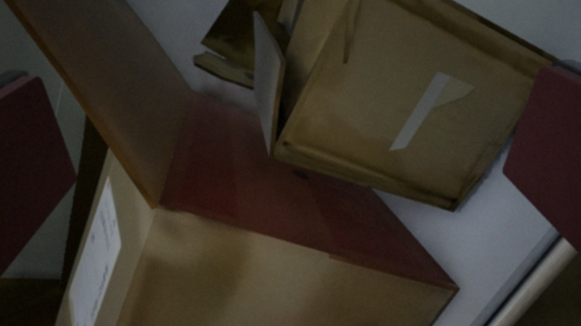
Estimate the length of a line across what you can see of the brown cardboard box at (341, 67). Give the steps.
Real span ≈ 24.3 cm
Opposite edges: (226, 3), (496, 153)
Apparent span = √((496 - 226)² + (153 - 3)²) = 309 px
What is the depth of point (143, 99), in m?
0.24
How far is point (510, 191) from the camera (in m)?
0.22
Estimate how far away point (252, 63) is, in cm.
35.6
